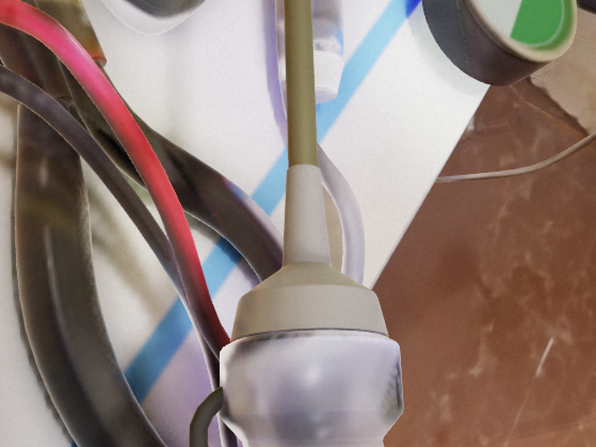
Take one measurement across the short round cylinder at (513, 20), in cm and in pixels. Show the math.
Actual size ≈ 5.0 cm
Endpoints: (426, 20), (576, 20)
Apparent size = 576 − 426 = 150 px
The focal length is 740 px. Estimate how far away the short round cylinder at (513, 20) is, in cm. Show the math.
Depth = focal length × actual size / apparent size = 740 × 5.0 / 150 = 24.7 cm
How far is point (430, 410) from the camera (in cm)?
116.3
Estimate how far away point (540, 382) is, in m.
1.275
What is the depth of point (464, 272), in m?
1.248
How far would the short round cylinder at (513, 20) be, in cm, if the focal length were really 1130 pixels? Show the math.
Depth = focal length × actual size / apparent size = 1130 × 5.0 / 150 = 37.7 cm
